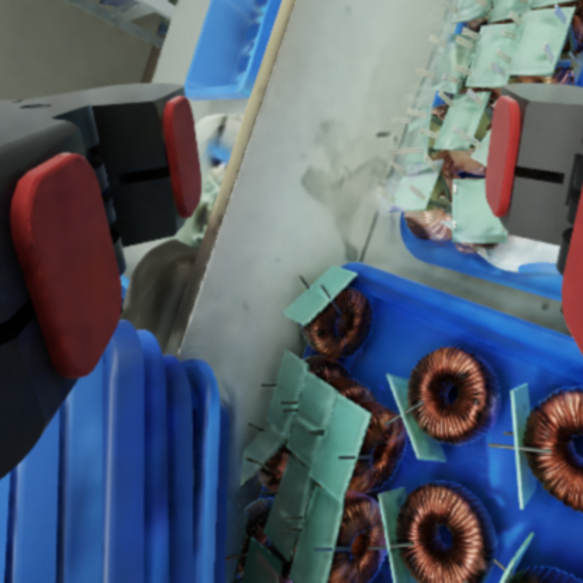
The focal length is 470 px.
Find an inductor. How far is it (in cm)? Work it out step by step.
Pixel: (359, 433)
Endpoints: (324, 488), (388, 407)
Size in pixels = sqrt((388 - 324)^2 + (488 - 407)^2) = 103 px
Real size ≈ 5.7 cm
Depth = focal length * real size / size in pixels = 470 * 5.7 / 103 = 26.0 cm
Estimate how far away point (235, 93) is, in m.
0.480
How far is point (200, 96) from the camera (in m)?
0.548
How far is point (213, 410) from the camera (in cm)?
20.4
